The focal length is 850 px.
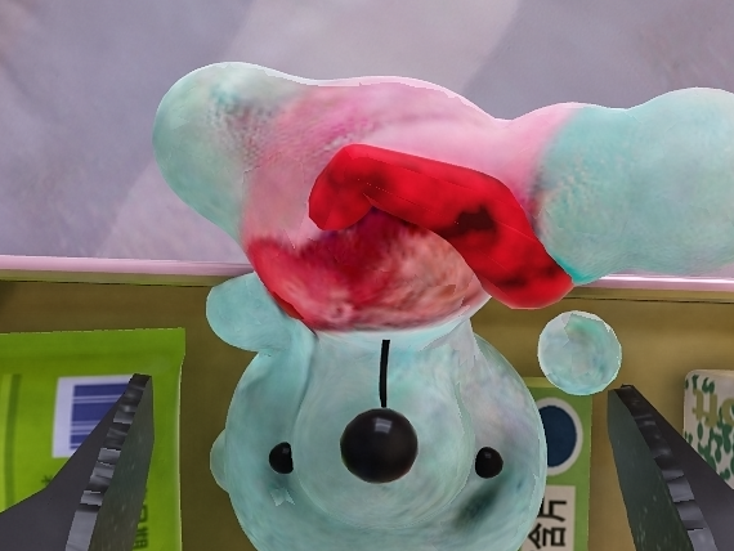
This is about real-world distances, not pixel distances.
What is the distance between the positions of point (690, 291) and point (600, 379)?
0.030 meters

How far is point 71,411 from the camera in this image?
0.528 ft

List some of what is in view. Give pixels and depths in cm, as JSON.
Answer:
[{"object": "turquoise plush bear", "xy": [329, 411], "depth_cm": 12.2}]

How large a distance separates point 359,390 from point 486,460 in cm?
2.6

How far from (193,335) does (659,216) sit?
0.130 metres

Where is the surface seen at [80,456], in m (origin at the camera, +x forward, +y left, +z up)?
(0.118, 0.040, -0.025)

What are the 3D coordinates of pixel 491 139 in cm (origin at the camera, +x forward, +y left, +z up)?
(11.5, -1.7, 1.8)

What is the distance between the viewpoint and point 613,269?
0.391ft

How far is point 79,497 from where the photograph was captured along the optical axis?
0.362 ft

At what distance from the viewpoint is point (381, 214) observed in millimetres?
108

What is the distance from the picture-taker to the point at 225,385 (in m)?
0.209

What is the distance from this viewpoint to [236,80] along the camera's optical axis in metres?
0.121

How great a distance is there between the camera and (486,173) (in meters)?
0.112

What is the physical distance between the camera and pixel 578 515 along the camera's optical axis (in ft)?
0.610
